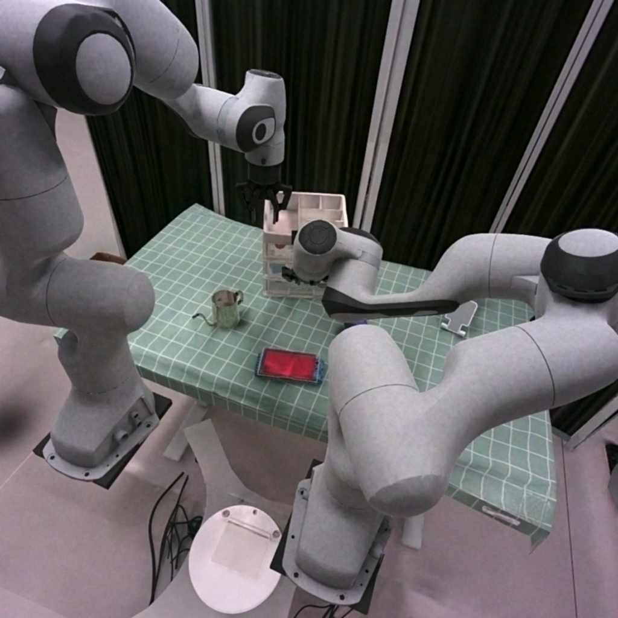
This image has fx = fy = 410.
The direct distance between the metal pitcher located at (222,315) and the spot at pixel (585,174) works out to 43 inches.
The distance between the lens and the metal pitcher located at (222,315) is 41 inches.
The straight-line distance between the spot at pixel (116,152) and the spot at pixel (189,203) is 14 inches.
From the lens, the spot at pixel (371,423) is about 19 inches away.
The extra depth of the spot at pixel (585,174) over the spot at pixel (180,38) is 24 inches.
Between the spot at pixel (116,152) and the spot at pixel (451,320), the nearer to the camera turns out to be the spot at pixel (451,320).
Seen from the camera, the spot at pixel (189,203) lies at a depth of 61 inches.
The distance from the camera to the spot at pixel (378,437) is 18 inches.
